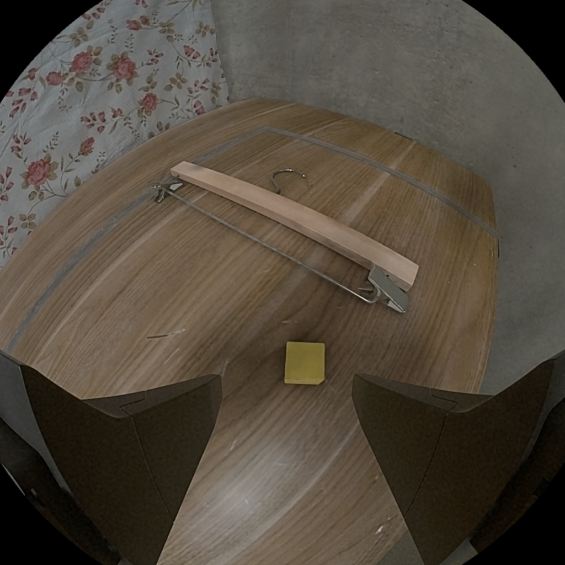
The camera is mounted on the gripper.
pointing at the wooden bar seen at (338,238): required horizontal and vertical move
(Unit: cm) Reply in plain English.
Shift 5.1 cm right and 8.4 cm up.
I'm trying to aim at point (283,453) — tell me the sideways and up/down shift. (Unit: cm) Reply in plain English.
0.1 cm left and 7.8 cm down should do it.
Which way, up or down in the wrist camera picture, should the jaws move so they point straight at point (311,464)? Reply in plain English.
Should be down.
